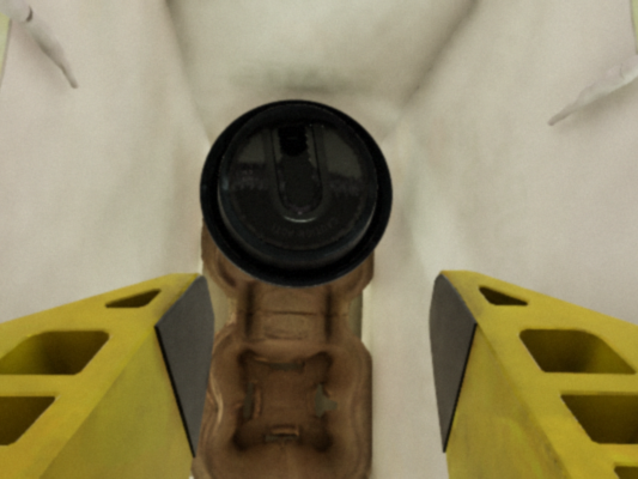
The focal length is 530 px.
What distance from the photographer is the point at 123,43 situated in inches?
6.11

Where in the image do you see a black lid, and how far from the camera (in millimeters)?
[296, 182], 233 millimeters

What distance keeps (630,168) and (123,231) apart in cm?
14.4

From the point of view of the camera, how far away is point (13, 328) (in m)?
0.066

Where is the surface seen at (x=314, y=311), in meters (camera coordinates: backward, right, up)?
(-0.307, -0.003, -0.042)

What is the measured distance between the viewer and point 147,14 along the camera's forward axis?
6.89 inches

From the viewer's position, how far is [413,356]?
22.3 cm

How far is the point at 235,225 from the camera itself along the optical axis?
0.743 ft

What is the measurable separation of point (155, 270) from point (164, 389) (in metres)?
0.152

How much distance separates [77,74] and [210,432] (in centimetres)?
22.1

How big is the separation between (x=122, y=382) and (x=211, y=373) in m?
0.251

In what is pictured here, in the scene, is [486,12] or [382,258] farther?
[382,258]

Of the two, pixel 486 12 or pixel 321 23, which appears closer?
pixel 486 12

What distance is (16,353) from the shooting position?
6.2 cm

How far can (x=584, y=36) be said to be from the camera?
12.1 cm

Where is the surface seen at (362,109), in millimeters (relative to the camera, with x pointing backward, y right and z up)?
(-277, 23, 68)

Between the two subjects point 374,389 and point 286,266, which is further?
point 374,389

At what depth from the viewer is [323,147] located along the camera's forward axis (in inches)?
9.33
